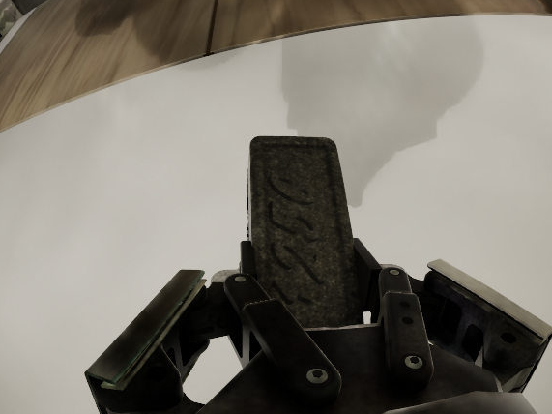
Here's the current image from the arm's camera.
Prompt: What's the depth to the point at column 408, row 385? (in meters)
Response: 0.071 m.

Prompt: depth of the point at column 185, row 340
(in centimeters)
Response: 11.8 cm.

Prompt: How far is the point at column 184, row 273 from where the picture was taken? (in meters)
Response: 0.119 m.

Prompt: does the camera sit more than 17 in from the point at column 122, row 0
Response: Yes.

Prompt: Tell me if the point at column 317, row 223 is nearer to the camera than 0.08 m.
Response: No.

